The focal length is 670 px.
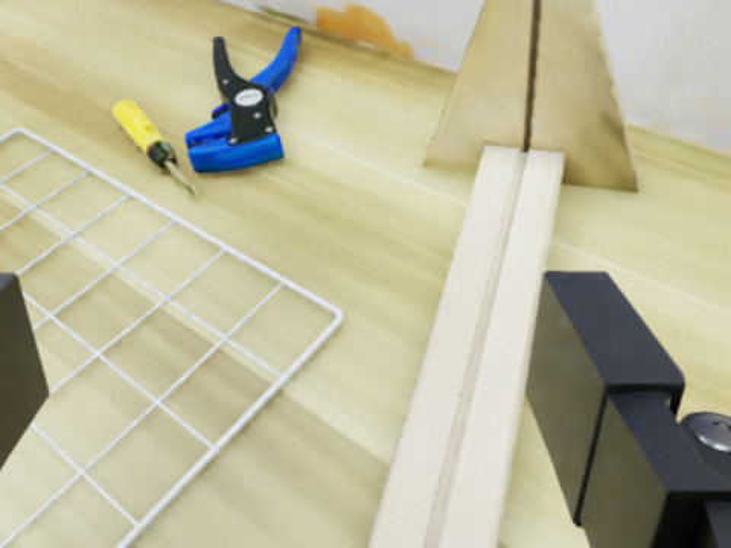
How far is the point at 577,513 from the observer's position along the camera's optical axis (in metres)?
0.067

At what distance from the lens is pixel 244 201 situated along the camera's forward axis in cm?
45.2

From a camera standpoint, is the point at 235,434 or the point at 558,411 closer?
the point at 558,411

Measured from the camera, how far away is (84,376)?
0.367 meters

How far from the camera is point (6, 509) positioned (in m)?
0.319

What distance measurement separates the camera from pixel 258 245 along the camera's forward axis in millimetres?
422

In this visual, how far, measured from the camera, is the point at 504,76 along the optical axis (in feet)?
1.268

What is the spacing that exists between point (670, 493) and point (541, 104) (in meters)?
0.370

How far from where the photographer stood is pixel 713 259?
376 mm

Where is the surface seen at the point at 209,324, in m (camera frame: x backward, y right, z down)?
(-0.383, -0.089, 0.029)

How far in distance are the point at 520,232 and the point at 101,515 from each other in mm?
255

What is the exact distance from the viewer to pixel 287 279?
39.4 centimetres

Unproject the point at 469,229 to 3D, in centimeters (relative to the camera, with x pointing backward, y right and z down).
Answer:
(-37.7, 5.8, -2.5)

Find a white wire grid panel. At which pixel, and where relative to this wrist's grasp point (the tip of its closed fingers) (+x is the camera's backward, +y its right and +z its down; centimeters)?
(242, 419), offset (-25.4, -5.1, 6.3)

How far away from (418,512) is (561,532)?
6.4 centimetres

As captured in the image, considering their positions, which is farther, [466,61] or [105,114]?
[105,114]

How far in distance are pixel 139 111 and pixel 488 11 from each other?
0.933ft

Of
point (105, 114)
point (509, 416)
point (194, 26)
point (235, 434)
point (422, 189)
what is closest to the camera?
point (509, 416)

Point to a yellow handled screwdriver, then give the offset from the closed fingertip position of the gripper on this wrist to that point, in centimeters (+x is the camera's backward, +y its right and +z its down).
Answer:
(145, 127), offset (-41.8, -15.4, -11.8)
